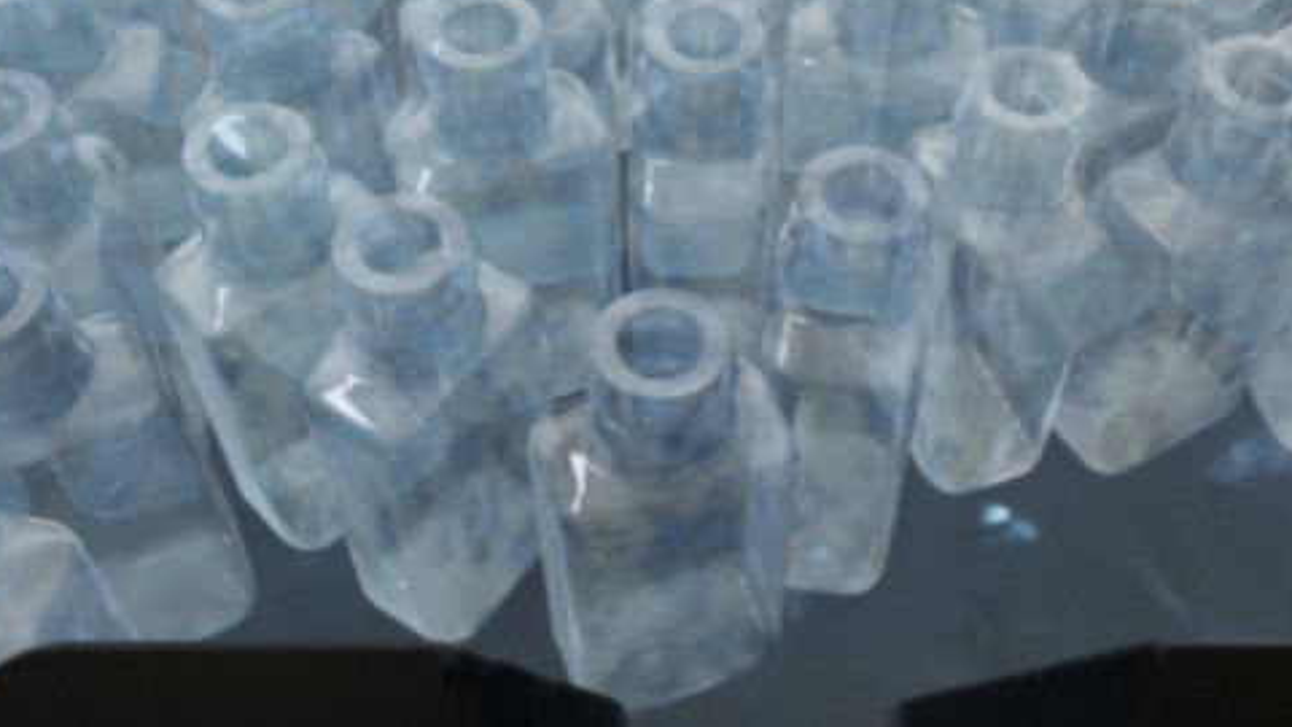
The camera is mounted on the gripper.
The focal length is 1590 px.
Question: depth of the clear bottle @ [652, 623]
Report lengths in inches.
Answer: Approximately 9.0 in.

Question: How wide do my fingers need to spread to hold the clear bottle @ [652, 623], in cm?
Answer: Close to 3.6 cm.

